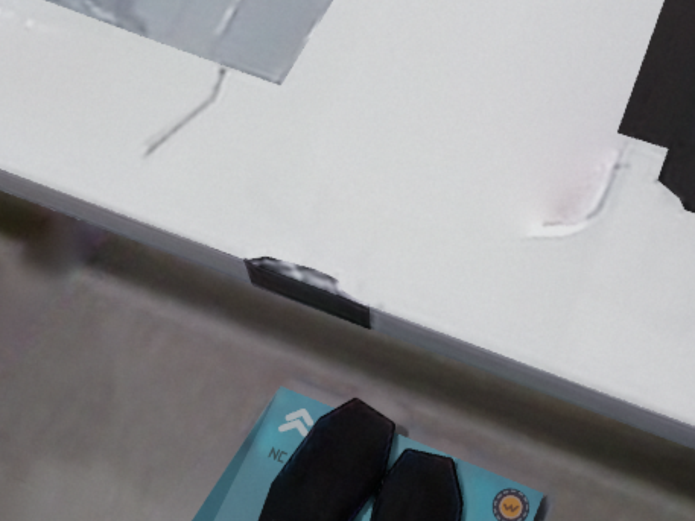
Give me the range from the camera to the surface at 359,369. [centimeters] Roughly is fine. 111 centimeters.
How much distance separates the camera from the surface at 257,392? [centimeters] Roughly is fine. 111 centimeters.
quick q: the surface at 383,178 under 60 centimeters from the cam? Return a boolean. True
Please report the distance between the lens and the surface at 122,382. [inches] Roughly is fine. 44 inches.
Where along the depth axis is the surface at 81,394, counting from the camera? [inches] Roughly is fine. 44 inches.
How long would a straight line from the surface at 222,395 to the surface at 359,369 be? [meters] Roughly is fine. 0.15 meters.
